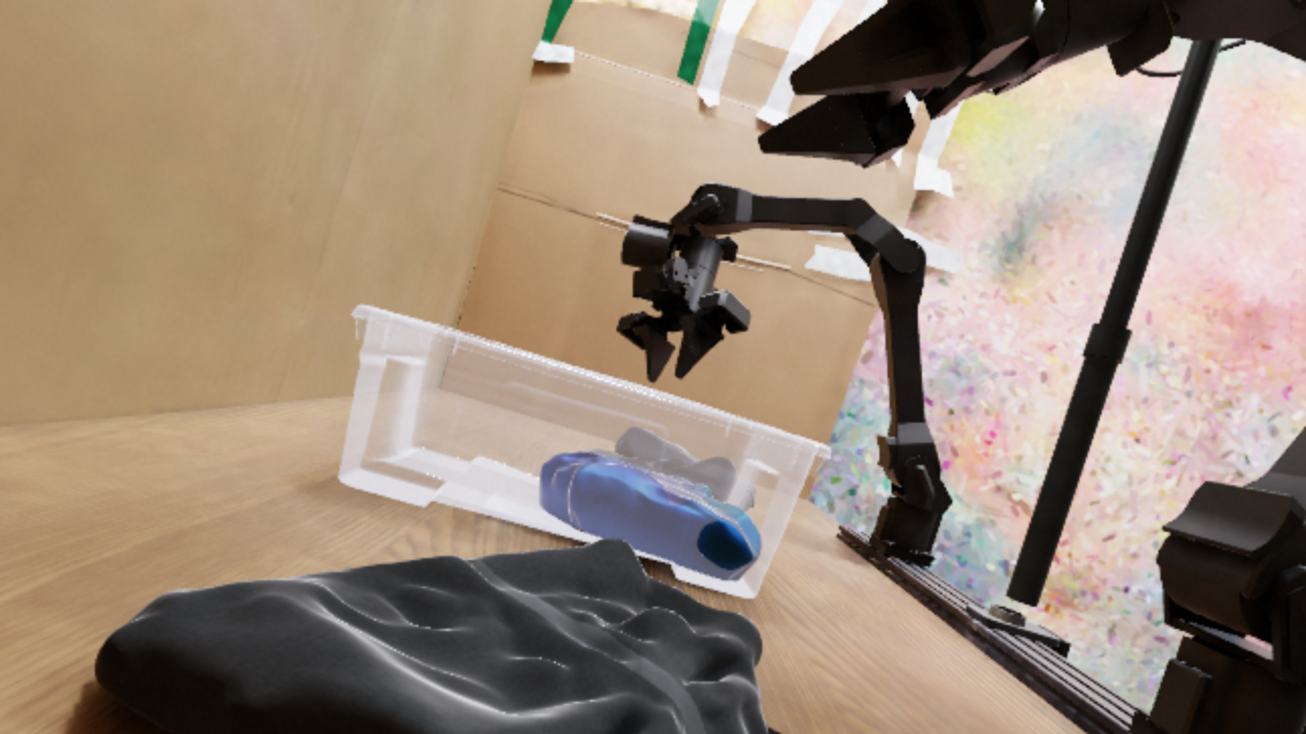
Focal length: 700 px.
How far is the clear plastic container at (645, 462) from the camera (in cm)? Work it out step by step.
Physical size ≈ 34.8 cm
Edges: (353, 394), (790, 517)
Apparent size = √((790 - 353)² + (517 - 394)²) = 454 px
Depth = focal length · physical size / apparent size = 700 · 34.8 / 454 = 53.7 cm
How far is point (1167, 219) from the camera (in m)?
1.465
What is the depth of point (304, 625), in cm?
20.6
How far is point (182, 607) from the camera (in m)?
0.216
